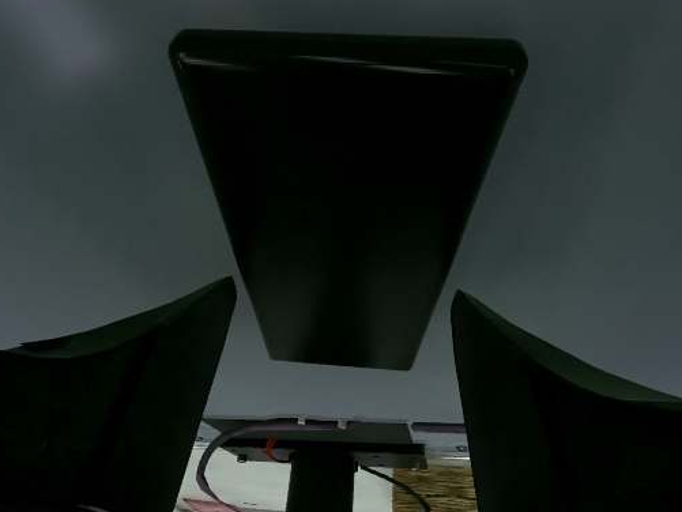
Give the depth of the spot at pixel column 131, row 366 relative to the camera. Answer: That's 86 millimeters.
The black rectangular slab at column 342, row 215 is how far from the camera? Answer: 114 millimeters.
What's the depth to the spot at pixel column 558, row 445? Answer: About 77 millimeters from the camera.
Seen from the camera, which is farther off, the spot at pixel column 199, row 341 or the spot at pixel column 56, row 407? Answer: Probably the spot at pixel column 199, row 341.
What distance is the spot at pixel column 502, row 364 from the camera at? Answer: The camera is 101 millimeters from the spot at pixel column 502, row 364.
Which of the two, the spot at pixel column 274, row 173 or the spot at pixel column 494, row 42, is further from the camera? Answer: Looks like the spot at pixel column 274, row 173.
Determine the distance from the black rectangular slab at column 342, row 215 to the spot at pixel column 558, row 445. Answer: Straight line: 73 millimeters.
